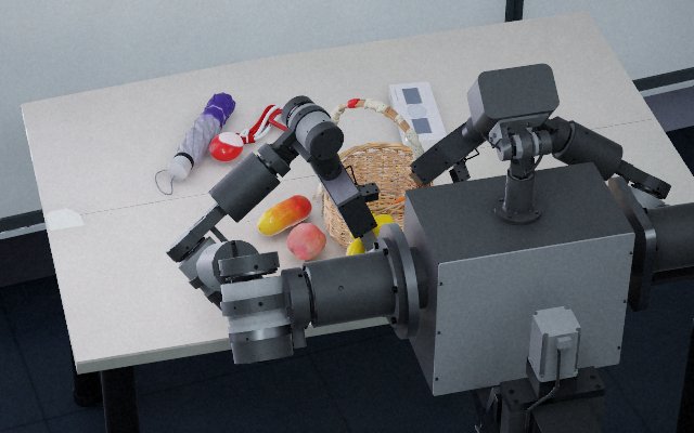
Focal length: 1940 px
nearer the camera? the pink lumpy fruit at (307, 241) or the spot at (311, 313)
Tell me briefly. -> The spot at (311, 313), it seems.
Tell me the distance between the spot at (632, 228) and the spot at (265, 249). Report lengths in feet. Round it. Tell me briefly. -> 3 feet or so.
Determine whether the spot at (441, 103) is positioned at a distance of less than 8 feet from the camera. -> No.
What's the depth to the spot at (265, 249) (feet)? Round it. Tell me briefly. -> Roughly 11 feet.
